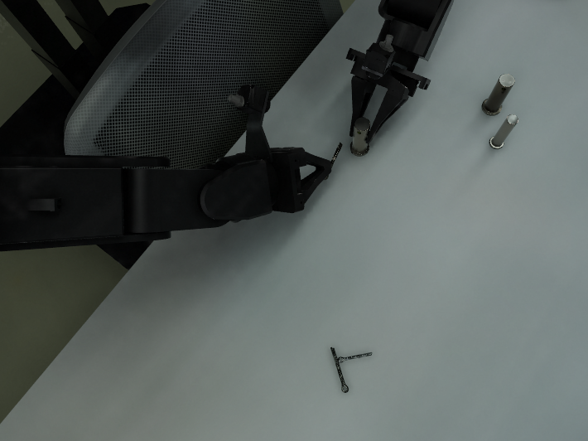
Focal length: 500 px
> whether pixel (16, 6) is farther from the viewer than pixel (211, 346)
Reply YES or NO.
YES.
> the depth at pixel (50, 167)? Reply in plain English.
It's about 40.3 centimetres away.
> Distance of pixel (255, 214) from the lens? Reply in plain English.
The camera is 51.1 centimetres from pixel (255, 214).
> If I'm looking through this camera, how far away is pixel (127, 266)? Reply in plain English.
Somewhere near 117.4 centimetres.
